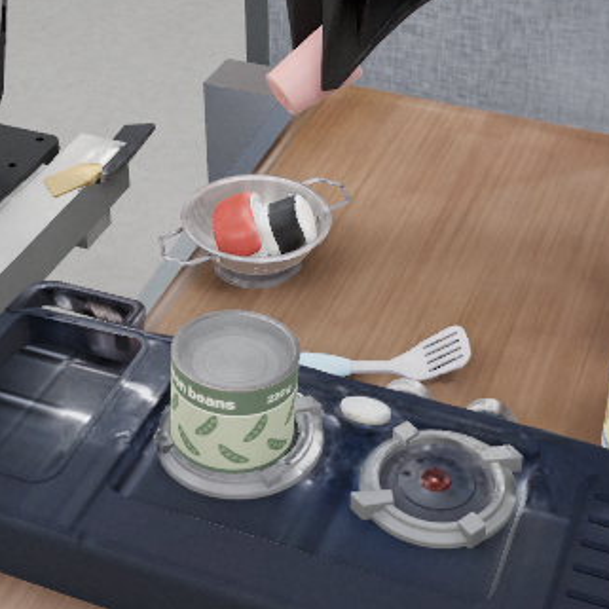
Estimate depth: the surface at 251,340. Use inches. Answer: Depth: 26.5 inches.
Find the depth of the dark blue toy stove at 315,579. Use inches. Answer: Approximately 24.2 inches.
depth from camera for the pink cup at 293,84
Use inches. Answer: 33.5 inches from the camera.
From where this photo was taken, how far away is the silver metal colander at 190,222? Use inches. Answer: Estimated at 34.0 inches.
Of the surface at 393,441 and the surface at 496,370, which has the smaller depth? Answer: The surface at 393,441 is closer.
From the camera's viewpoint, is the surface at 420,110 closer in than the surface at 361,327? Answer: Nope.
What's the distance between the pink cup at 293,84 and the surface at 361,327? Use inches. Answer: My estimate is 6.4 inches.
